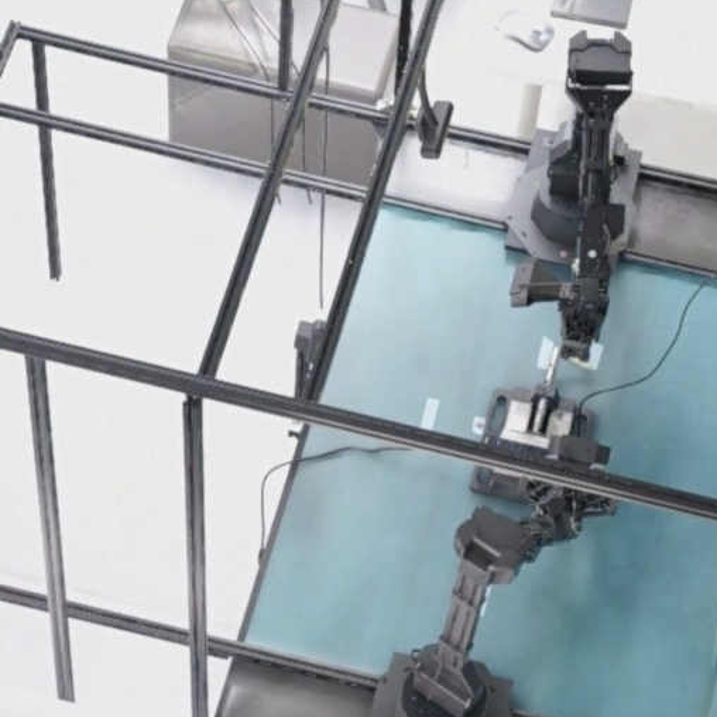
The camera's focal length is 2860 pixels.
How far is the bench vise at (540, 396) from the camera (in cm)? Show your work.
Actual size ≈ 13.2 cm
Endpoints: (492, 391), (575, 400)
Size in the image = √((575 − 492)² + (400 − 391)²) = 83 px
Distance from the camera = focal length × actual size ÷ size in the image = 2860 × 13.2 ÷ 83 = 454.8 cm
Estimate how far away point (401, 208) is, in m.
4.69
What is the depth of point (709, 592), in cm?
434.6
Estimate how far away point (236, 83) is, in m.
4.80
